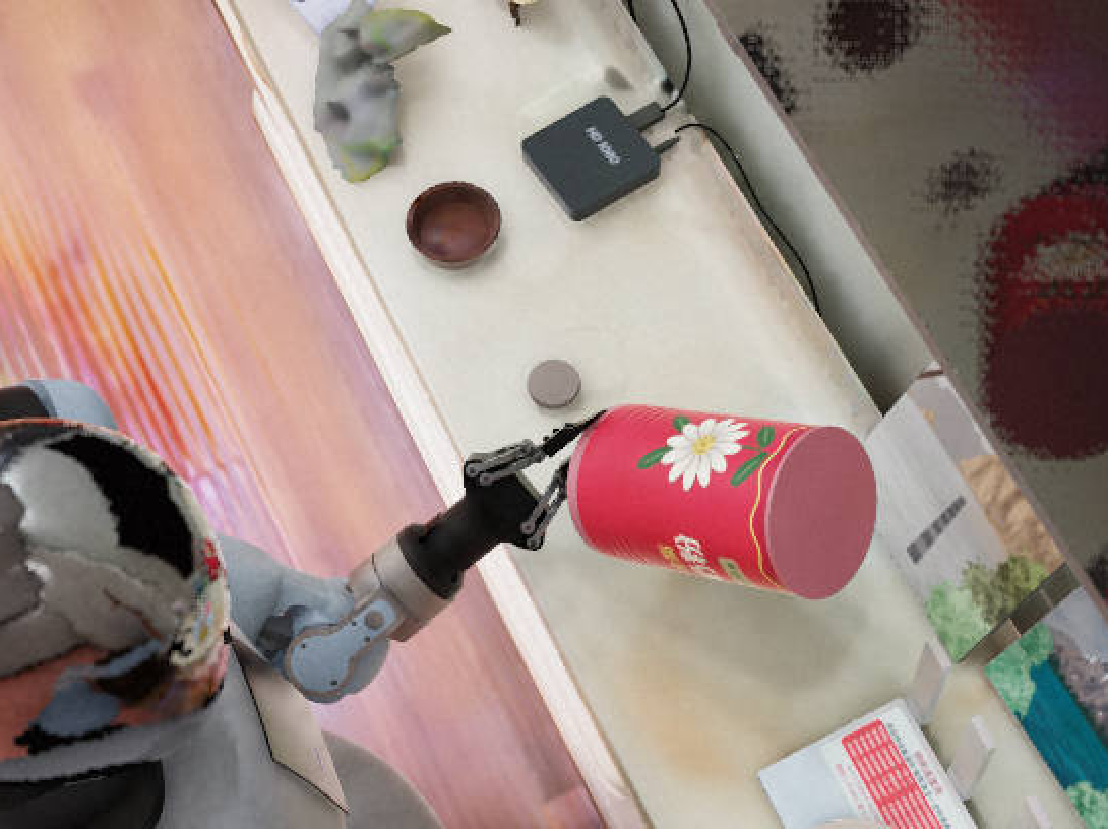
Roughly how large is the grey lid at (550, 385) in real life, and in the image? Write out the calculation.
Actual size ≈ 4.8 cm
Endpoints: (527, 385), (580, 385)
Apparent size = 580 - 527 = 53 px
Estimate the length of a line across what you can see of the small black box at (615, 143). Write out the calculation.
Actual size ≈ 14.3 cm
Endpoints: (543, 185), (666, 115)
Apparent size = √((666 - 543)² + (185 - 115)²) = 142 px
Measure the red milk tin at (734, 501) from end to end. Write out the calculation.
Actual size ≈ 24.4 cm
Endpoints: (567, 483), (876, 518)
Apparent size = √((876 - 567)² + (518 - 483)²) = 311 px
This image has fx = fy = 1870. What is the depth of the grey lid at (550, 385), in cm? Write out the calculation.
Depth = focal length × actual size / apparent size = 1870 × 4.8 / 53 = 169.4 cm
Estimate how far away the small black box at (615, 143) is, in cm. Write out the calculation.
Depth = focal length × actual size / apparent size = 1870 × 14.3 / 142 = 188.3 cm
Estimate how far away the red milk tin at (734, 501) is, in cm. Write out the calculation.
Depth = focal length × actual size / apparent size = 1870 × 24.4 / 311 = 146.7 cm
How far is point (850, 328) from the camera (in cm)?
179.6
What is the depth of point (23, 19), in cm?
248.2
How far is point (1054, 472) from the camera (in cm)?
122.6
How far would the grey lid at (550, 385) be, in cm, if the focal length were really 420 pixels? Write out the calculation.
Depth = focal length × actual size / apparent size = 420 × 4.8 / 53 = 38.0 cm
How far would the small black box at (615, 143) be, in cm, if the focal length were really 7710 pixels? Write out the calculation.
Depth = focal length × actual size / apparent size = 7710 × 14.3 / 142 = 776.4 cm
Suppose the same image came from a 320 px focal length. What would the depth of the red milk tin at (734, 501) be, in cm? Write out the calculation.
Depth = focal length × actual size / apparent size = 320 × 24.4 / 311 = 25.1 cm
